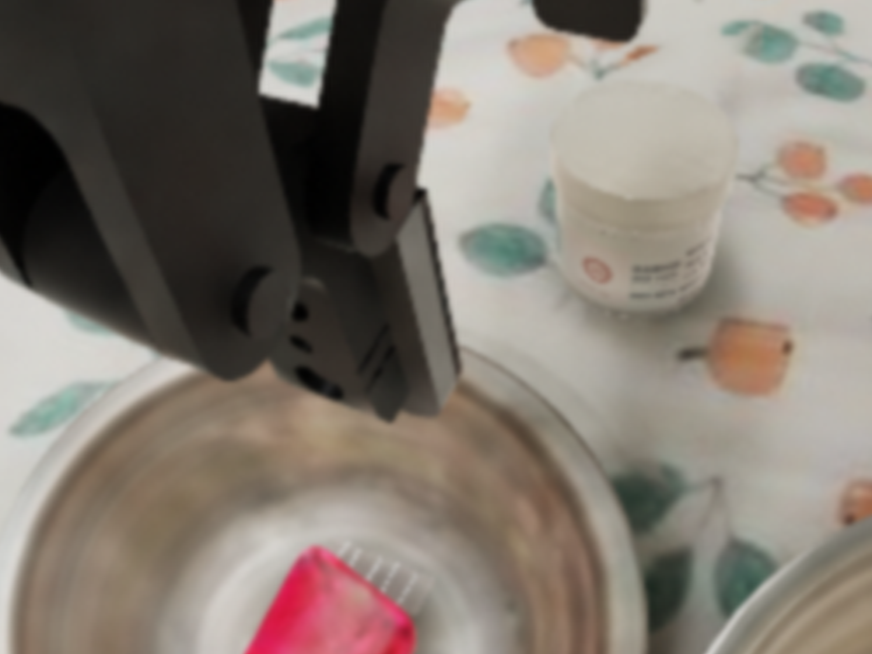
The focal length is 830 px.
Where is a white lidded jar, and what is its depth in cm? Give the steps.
Position in the image: (660, 278)
Edge pixels: (557, 251), (710, 268)
Apparent size = √((710 − 557)² + (268 − 251)²) = 154 px
Real size ≈ 4.4 cm
Depth = focal length × real size ÷ apparent size = 830 × 4.4 ÷ 154 = 23.7 cm
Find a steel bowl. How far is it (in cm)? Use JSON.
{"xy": [197, 487], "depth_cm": 18.0}
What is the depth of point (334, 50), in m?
0.063
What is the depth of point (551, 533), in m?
0.162
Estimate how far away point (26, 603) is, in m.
0.135
